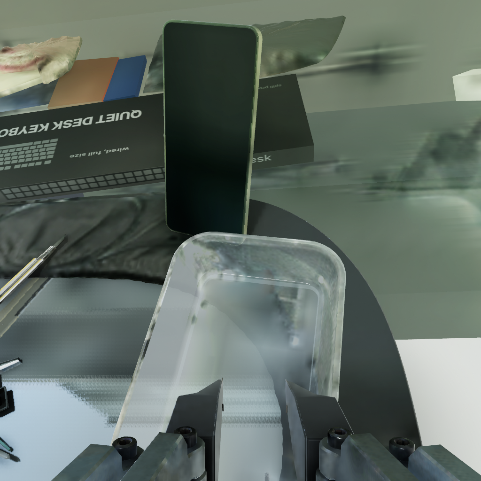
Determine the vertical component, in the gripper camera image, of the yellow grey utility knife's offset from the gripper's pointing line.
=> 1.8 cm up.
Which horizontal and vertical shift centers the end effector on the phone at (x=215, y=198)?
=> 2.5 cm left, 8.5 cm up.
Looking at this frame, how far are the fingertips from the spot at (x=348, y=275)?
=> 18.0 cm.
The spot at (x=376, y=411) and the spot at (x=238, y=137), which one is more close to the robot fingers?
=> The spot at (x=376, y=411).
Checking: how far is the phone from my camera right now?
=> 33.5 cm.
Please report the left/right offset of the yellow grey utility knife from the gripper.
=> 19.1 cm left.
Distance from the jaw tips to the yellow grey utility knife along the approach axis?
=> 18.6 cm.
